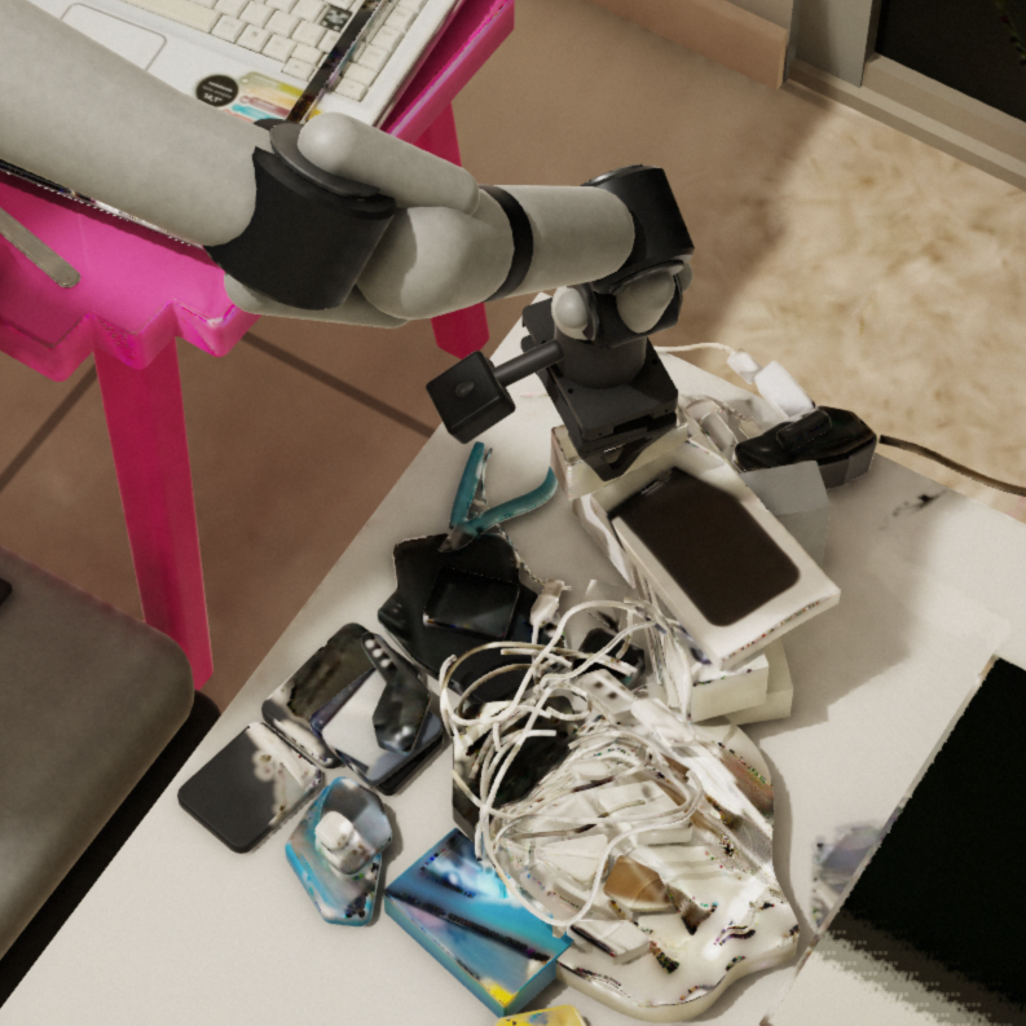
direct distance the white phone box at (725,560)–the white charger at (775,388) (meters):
0.19
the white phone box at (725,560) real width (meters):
0.09
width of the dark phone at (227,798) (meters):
0.08
